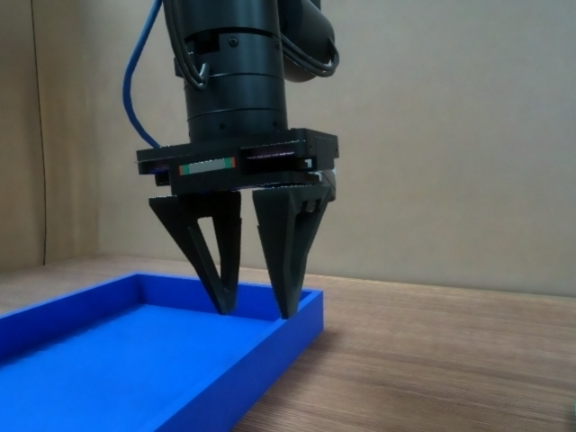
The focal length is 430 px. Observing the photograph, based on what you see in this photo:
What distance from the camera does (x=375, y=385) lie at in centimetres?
31.3

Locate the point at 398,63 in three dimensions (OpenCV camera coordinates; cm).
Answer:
(14.2, -19.5, 54.8)

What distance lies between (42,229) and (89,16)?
38.0 cm

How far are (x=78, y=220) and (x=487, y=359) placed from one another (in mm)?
708

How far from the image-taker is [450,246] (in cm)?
54.3

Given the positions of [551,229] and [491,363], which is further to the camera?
[551,229]

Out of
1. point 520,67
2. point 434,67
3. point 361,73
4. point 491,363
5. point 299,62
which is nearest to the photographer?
point 299,62

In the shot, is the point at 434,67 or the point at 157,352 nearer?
the point at 157,352

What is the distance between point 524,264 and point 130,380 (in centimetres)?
44.4

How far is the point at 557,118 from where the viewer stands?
1.558ft

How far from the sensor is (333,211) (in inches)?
24.06

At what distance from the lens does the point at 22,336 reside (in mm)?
379

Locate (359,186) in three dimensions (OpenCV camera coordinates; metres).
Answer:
(0.099, -0.040, 0.590)

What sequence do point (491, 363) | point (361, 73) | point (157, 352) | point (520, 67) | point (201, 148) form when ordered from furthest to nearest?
point (361, 73), point (520, 67), point (157, 352), point (491, 363), point (201, 148)

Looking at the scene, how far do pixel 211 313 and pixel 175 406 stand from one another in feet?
0.80

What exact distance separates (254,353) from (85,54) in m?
0.71

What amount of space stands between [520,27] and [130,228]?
668mm

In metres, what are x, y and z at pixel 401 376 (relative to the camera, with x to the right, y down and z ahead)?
(0.087, 0.122, 0.325)

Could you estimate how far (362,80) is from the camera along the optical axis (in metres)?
0.57

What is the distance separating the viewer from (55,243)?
2.479 ft

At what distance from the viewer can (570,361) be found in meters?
0.34

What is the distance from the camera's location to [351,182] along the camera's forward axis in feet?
1.95
